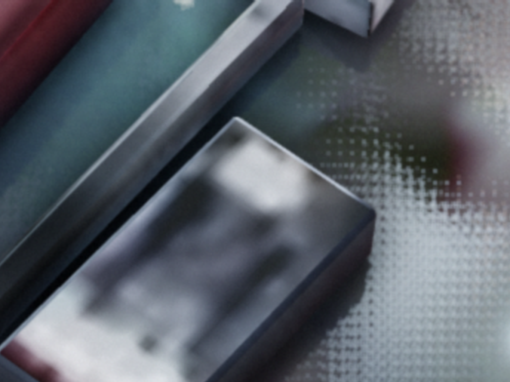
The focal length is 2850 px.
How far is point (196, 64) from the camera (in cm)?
81.3
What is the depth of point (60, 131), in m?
0.81
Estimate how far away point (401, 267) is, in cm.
80.1
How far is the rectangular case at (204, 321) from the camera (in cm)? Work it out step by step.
Physical size ≈ 5.3 cm
Edges: (114, 235), (257, 371)
Size in the image = √((257 − 114)² + (371 − 235)²) = 197 px
Distance = focal length × physical size ÷ size in the image = 2850 × 5.3 ÷ 197 = 76.7 cm
